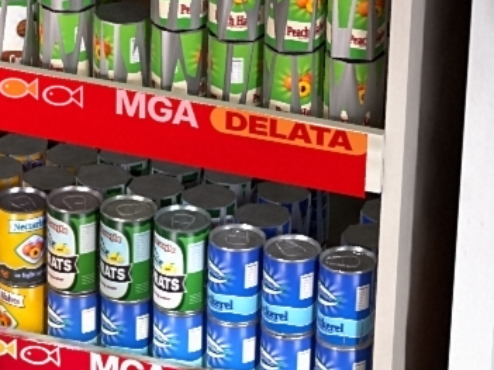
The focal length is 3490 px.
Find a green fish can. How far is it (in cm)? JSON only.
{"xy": [178, 259], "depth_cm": 324.1}
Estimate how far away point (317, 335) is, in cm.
323.1
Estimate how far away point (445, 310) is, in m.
3.329
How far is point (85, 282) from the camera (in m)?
3.301
